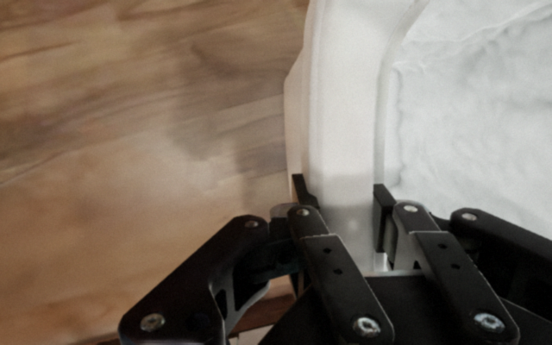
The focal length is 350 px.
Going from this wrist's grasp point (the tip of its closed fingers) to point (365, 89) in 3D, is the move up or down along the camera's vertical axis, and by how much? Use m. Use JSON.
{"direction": "up", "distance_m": 0.041}

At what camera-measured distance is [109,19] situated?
26.16 inches

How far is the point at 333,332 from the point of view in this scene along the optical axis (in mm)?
78

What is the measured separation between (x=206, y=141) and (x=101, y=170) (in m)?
0.222

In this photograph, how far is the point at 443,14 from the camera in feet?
1.070

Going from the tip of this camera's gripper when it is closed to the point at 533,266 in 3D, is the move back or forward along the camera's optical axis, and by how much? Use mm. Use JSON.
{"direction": "back", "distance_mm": 70}

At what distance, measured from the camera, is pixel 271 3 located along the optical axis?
0.669 metres

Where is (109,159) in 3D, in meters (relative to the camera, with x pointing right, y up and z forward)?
(-0.336, 0.025, 0.718)

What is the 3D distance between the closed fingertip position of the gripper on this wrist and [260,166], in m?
0.560

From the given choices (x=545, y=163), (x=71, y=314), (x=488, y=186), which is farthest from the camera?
(x=71, y=314)

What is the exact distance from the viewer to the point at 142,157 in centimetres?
71.9

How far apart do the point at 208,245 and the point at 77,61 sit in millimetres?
710

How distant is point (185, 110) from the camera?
703 mm

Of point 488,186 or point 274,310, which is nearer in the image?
point 488,186

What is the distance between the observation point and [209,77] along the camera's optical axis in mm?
692

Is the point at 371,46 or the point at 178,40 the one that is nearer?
the point at 371,46

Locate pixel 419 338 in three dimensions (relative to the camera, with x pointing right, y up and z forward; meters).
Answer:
(0.032, -0.037, 0.079)

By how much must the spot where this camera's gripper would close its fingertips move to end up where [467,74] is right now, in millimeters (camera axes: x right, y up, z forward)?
(234, 144, 313)

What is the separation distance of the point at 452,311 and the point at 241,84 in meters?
0.659

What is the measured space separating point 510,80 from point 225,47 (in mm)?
478

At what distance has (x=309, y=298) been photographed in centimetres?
9.1

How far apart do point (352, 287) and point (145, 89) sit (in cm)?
69.2

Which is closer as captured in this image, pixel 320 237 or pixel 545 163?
pixel 320 237

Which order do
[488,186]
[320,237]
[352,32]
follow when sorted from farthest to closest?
[488,186] > [352,32] > [320,237]

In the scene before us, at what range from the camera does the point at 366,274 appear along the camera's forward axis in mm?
101

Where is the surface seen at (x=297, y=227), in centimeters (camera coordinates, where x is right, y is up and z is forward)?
(0.7, -1.8, 11.8)

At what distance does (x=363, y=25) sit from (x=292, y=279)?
3.76 inches
